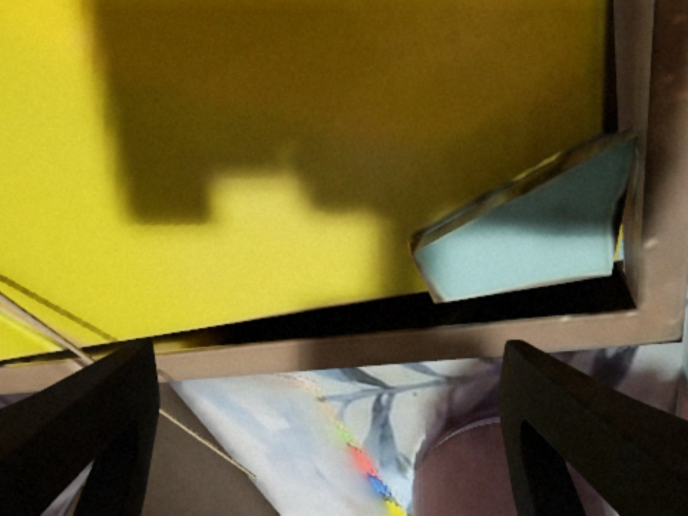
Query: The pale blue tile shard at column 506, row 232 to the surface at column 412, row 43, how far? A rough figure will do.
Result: approximately 5 centimetres
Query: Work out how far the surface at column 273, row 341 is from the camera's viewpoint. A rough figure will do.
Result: approximately 18 centimetres
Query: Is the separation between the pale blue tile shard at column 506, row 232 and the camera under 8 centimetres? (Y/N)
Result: N
